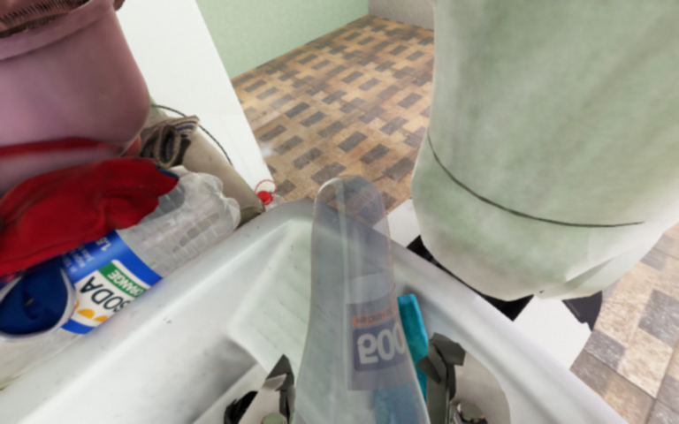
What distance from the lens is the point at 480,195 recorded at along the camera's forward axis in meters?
0.219

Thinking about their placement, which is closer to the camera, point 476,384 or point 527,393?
point 476,384

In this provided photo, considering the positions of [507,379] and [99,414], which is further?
[99,414]

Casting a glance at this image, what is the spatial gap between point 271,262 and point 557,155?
298mm

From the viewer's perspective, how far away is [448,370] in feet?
0.335

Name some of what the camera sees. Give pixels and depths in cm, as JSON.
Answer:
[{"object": "red cloth", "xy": [27, 215], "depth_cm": 21.3}, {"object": "clear bottle", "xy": [358, 333], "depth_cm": 12.2}]

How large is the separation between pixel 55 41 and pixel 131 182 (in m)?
0.135

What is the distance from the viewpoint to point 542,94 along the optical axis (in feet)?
0.456

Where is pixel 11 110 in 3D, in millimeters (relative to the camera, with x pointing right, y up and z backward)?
(-286, 88, -229)

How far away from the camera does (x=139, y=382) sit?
29.0 cm

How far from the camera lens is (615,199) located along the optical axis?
0.165 metres

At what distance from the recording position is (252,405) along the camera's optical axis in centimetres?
10.6

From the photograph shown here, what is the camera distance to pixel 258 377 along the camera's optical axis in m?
0.465

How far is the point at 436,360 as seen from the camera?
0.112m

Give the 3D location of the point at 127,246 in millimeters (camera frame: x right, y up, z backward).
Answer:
(-210, -34, -261)

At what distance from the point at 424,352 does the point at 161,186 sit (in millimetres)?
311

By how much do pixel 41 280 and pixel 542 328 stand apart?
2.884 ft

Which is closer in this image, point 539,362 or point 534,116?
point 534,116
